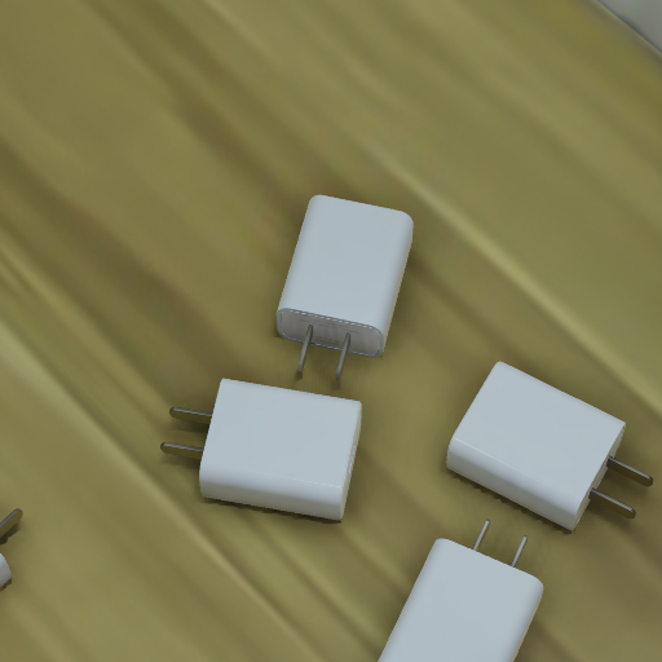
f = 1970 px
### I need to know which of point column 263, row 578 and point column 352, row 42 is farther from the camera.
Point column 352, row 42.

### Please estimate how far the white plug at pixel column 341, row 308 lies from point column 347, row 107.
About 98 mm.

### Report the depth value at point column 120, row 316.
About 671 mm.

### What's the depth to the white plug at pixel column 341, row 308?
About 646 mm.

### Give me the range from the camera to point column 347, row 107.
About 712 mm.

